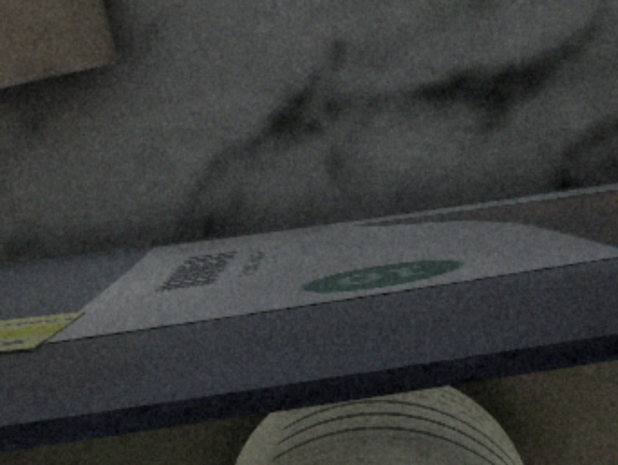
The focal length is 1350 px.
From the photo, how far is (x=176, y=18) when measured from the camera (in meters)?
0.20

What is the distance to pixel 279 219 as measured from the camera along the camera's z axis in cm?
20.6

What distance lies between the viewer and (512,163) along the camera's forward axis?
20.4 cm

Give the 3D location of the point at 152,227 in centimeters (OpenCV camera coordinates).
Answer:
(-2.4, -0.1, 20.7)

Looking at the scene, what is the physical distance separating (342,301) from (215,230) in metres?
0.08

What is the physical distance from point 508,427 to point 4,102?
0.298 ft

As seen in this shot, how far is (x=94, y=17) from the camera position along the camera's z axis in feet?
0.63

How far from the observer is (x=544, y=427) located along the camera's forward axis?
8.12 inches

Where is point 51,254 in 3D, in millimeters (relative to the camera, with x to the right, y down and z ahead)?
(-39, 3, 208)

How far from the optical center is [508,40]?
202 mm

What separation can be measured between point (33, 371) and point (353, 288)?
3.4 centimetres

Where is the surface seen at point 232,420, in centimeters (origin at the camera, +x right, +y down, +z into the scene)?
(-1.2, 2.9, 20.8)

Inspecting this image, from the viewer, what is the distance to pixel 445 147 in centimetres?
20.4

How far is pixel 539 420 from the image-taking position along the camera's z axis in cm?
20.6

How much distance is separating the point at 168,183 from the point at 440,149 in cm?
4.1

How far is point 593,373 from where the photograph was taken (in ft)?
0.67
